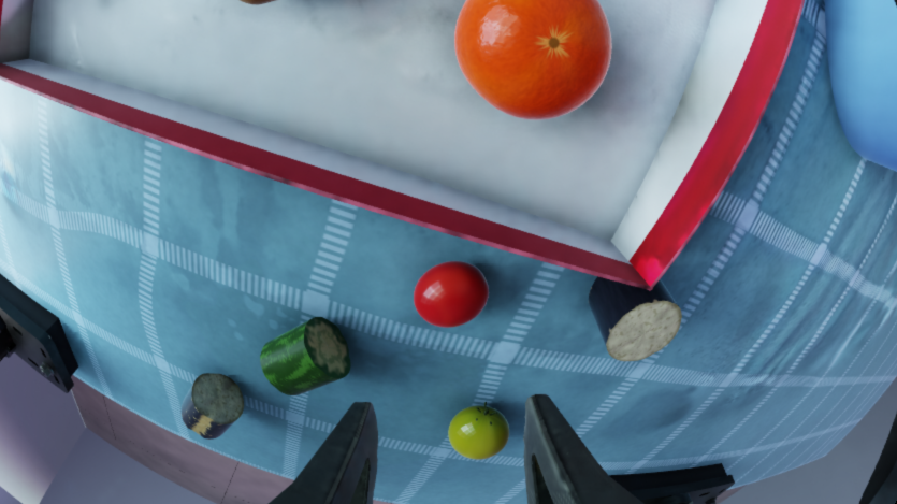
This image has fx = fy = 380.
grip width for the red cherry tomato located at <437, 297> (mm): 28
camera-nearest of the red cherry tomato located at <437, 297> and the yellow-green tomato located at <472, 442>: red cherry tomato
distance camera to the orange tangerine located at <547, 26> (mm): 79
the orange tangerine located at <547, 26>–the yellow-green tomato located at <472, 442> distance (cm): 18
